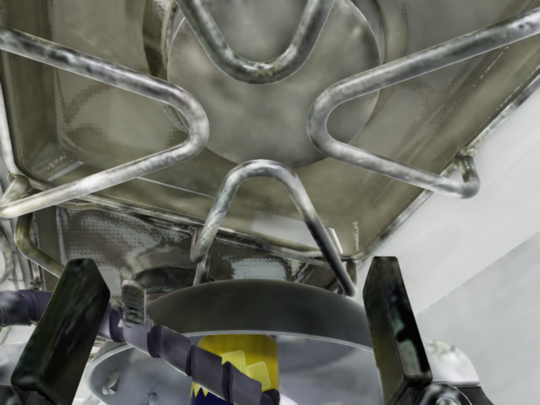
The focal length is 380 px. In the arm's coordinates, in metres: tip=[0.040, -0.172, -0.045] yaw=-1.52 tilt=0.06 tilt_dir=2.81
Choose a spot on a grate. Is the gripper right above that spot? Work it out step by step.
Grate: at (304, 204)
Going straight down, the gripper lands at: (243, 174)
Gap right in the image ≈ 0.025 m
Gap up in the image ≈ -0.018 m
Image right, in the arm's axes = (cos(yaw), sin(yaw)) = (cos(-1.52), sin(-1.52)) = (0.051, -0.999)
Image up, in the arm's axes = (-sin(yaw), cos(yaw)) = (0.999, 0.051)
Move = gap right × image right + gap up × image up = 0.025 × (0.051, -0.999) + (-0.018) × (0.999, 0.051) = (-0.017, -0.026) m
Target = tip + move = (0.040, -0.172) + (-0.017, -0.026) = (0.023, -0.198) m
Distance to move = √((-0.017)² + (-0.026)²) = 0.031 m
Lined up (within 0.02 m)? 0.031 ≥ 0.02, so no
